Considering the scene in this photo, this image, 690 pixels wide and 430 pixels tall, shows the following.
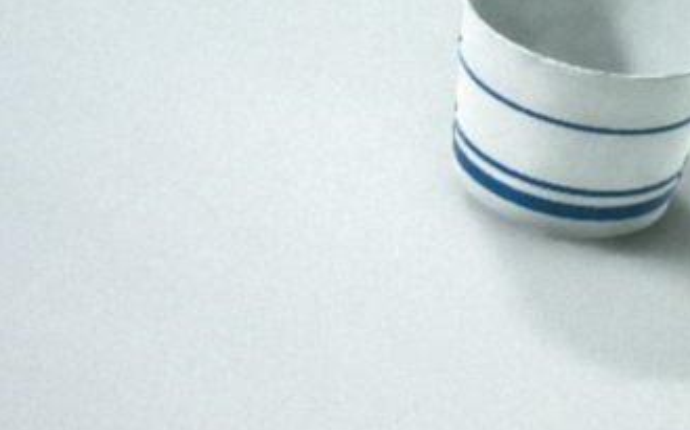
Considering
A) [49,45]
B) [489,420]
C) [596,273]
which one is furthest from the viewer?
[49,45]

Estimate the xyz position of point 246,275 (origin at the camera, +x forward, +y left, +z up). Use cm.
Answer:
(78.1, 2.5, -1.5)

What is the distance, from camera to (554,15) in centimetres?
85.8

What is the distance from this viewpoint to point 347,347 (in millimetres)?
761

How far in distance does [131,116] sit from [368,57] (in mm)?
84

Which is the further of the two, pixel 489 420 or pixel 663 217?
pixel 663 217

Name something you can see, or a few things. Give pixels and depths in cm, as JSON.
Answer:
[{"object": "white cup", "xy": [558, 47], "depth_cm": 86.2}]

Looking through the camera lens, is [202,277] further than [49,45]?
No

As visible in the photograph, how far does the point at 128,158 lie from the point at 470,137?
91 millimetres

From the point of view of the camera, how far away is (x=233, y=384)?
0.739 metres

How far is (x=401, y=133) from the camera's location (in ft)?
2.812

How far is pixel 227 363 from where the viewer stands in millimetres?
746

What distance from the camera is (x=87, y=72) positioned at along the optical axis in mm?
859

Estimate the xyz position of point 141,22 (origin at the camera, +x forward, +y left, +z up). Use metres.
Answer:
(0.889, 0.058, 0.055)

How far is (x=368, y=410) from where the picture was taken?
0.739 meters

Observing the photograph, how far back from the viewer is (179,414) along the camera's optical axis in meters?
0.725

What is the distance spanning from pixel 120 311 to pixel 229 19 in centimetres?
16.3

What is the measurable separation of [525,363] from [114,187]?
121 millimetres
